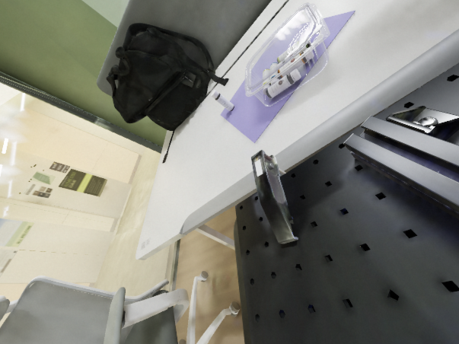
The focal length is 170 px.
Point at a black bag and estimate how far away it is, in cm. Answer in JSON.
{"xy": [148, 58], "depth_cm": 67.4}
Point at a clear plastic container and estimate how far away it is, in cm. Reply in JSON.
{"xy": [304, 27], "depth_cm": 31.6}
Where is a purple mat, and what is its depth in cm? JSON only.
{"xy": [243, 112], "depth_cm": 48.6}
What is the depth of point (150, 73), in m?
0.69
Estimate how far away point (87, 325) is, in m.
0.85
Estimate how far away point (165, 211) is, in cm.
59.9
